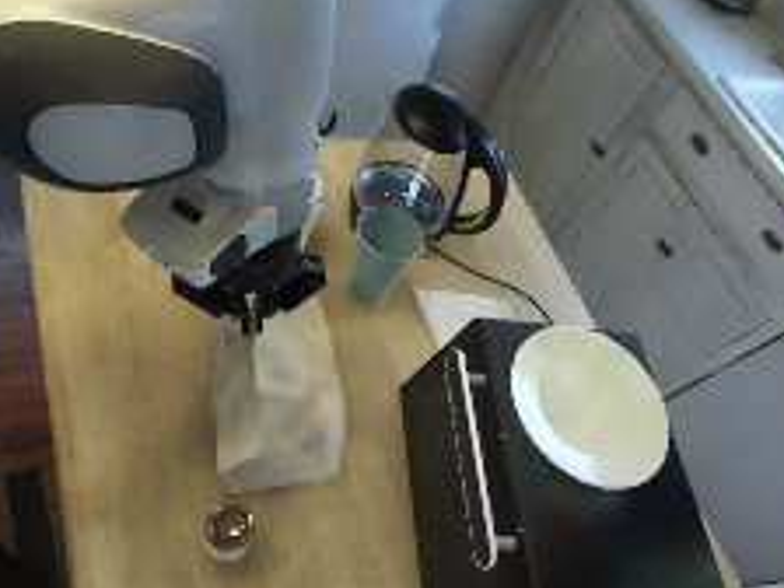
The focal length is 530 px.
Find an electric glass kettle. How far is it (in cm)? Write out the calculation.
Location: (418, 138)
Edge pixels: (364, 149), (507, 185)
Apparent size = √((507 - 364)² + (185 - 149)²) = 147 px
Actual size ≈ 19.7 cm
Distance = focal length × actual size / apparent size = 530 × 19.7 / 147 = 71.0 cm
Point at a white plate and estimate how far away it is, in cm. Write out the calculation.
Location: (621, 435)
Edge pixels: (525, 343), (654, 472)
Apparent size = √((654 - 525)² + (472 - 343)²) = 182 px
Actual size ≈ 17.1 cm
Distance = focal length × actual size / apparent size = 530 × 17.1 / 182 = 49.8 cm
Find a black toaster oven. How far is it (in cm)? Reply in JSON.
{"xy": [551, 565], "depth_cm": 44.0}
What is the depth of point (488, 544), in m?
0.427
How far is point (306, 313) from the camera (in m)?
0.726
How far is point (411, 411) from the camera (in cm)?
64.9
